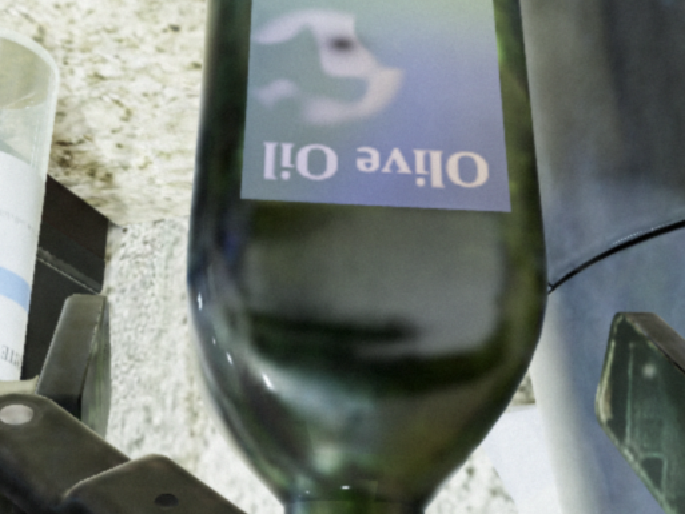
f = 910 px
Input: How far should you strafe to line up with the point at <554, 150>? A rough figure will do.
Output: Just about 8 cm to the right.
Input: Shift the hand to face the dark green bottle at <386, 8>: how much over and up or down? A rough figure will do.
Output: Jog 1 cm to the right and 5 cm up.
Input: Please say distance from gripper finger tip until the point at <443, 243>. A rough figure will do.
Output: 3 cm.
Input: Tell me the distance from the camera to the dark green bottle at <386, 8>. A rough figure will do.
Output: I'd say 20 cm.
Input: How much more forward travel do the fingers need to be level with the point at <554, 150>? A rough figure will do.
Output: I'd say 13 cm.
